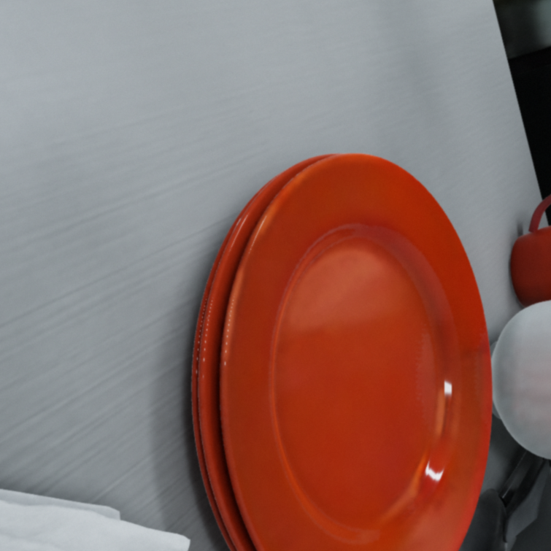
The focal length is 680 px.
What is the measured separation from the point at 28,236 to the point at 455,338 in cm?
29.1

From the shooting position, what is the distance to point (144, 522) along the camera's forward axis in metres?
0.293

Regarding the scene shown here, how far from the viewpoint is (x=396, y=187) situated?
41.0 centimetres

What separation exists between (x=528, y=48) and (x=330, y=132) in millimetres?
373

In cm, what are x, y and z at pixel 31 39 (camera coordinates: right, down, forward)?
(-9.7, -9.4, 28.0)

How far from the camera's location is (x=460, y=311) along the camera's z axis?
1.504ft

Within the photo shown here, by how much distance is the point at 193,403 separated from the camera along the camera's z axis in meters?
0.295

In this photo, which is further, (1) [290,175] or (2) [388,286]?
(2) [388,286]

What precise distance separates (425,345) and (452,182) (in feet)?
0.502

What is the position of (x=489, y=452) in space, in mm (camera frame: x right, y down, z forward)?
(169, 140, 530)

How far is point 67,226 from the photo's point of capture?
28.2 cm

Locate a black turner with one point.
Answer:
[513,525]

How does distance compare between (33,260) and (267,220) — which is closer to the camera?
(33,260)

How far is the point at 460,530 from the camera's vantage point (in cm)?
42.3

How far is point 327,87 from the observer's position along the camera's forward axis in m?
0.422

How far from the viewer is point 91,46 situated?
30.0 centimetres

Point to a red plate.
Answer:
[325, 442]

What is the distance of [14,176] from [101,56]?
0.071 metres

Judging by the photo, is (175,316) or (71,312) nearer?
(71,312)
